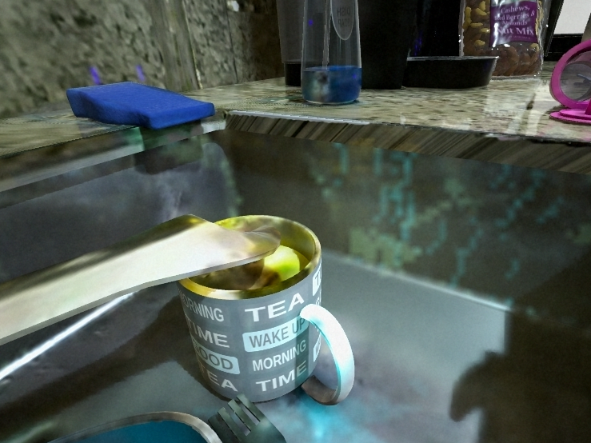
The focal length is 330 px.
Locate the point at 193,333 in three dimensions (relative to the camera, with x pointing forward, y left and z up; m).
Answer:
(0.188, 0.057, -0.064)

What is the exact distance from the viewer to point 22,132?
0.257 metres

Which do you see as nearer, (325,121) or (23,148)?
(23,148)

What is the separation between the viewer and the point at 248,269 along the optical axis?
8.27 inches

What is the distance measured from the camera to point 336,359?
0.524 ft

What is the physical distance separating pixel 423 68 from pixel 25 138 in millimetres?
399

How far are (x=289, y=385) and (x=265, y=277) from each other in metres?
0.068

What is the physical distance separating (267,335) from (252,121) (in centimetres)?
20.7

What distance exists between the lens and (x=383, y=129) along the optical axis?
243mm

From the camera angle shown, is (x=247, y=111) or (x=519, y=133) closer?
(x=519, y=133)

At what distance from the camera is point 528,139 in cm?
19.5

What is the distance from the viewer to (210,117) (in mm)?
320

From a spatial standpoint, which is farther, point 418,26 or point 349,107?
point 418,26

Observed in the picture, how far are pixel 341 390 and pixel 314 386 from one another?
0.035m

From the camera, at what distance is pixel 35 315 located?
0.361 ft

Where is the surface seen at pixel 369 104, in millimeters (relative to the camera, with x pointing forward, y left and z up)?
(320, -74, 116)

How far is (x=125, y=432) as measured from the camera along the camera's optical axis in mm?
146
